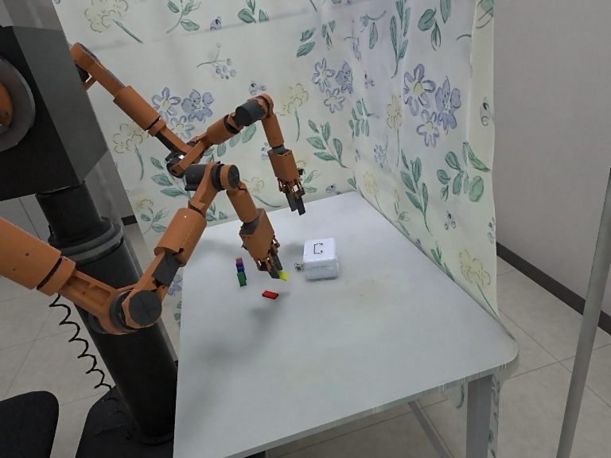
In this image, the depth of the white lock box at pixel (314,252) is roughly 111.7 centimetres.
Between the spot at (267,331) and the spot at (572,412), the nearer to the camera turns out to be the spot at (572,412).
The spot at (404,283) is at a depth of 103.4 centimetres.
The distance from the camera to the spot at (389,233) comes out to 127.7 centimetres.
